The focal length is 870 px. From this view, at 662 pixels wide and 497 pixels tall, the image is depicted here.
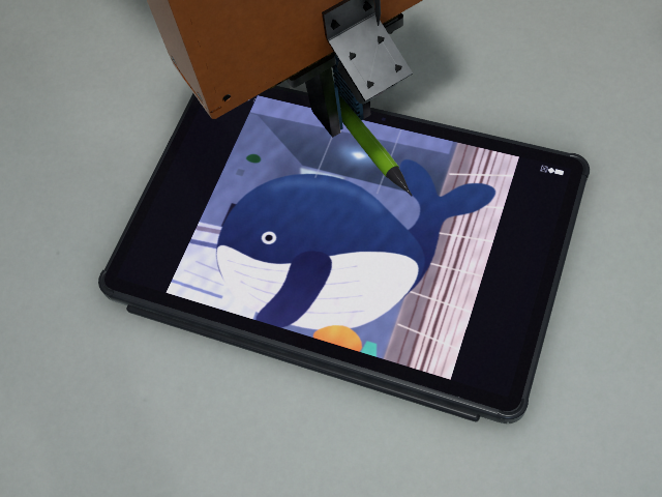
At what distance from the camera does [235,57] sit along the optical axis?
387 mm

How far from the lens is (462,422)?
464 millimetres

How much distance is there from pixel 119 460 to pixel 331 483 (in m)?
0.118

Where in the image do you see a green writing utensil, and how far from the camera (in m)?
[372, 149], 0.486 m

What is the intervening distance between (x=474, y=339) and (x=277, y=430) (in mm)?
118

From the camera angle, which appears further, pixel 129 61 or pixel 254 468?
pixel 129 61

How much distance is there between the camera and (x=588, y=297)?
489mm

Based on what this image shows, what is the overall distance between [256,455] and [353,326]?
0.087 meters

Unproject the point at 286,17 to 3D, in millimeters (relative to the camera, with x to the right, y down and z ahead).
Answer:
(-20, -103, 385)

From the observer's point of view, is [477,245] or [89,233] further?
[89,233]

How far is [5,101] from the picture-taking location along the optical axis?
593 millimetres

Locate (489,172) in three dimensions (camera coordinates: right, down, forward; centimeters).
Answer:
(9.4, -4.5, 51.7)

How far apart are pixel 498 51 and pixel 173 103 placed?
21.8 cm

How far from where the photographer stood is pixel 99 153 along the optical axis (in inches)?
22.28

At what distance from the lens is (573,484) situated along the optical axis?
1.459ft

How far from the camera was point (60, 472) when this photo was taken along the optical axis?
1.551ft

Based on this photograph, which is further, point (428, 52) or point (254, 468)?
point (428, 52)

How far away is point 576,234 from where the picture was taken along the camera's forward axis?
1.663ft
